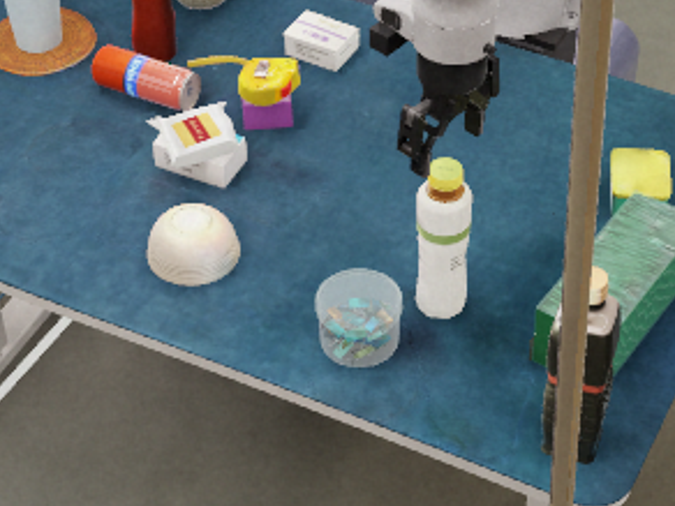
Q: Guess how far point x=514, y=98 is from the lens. (in m) Answer in JSON.
A: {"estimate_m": 2.32}
Q: Estimate how far from the lens point x=350, y=112 is. (in m) Answer in JSON.
A: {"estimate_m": 2.31}
Q: Which lies at a shorter distance from the camera: the white bottle at x=440, y=246 or the brown woven round coaster at x=3, y=51? Answer in JSON.
A: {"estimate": "white bottle"}
Q: How far away from the viewer does point x=629, y=45 sit? (in m) Answer in JSON.
A: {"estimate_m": 2.99}
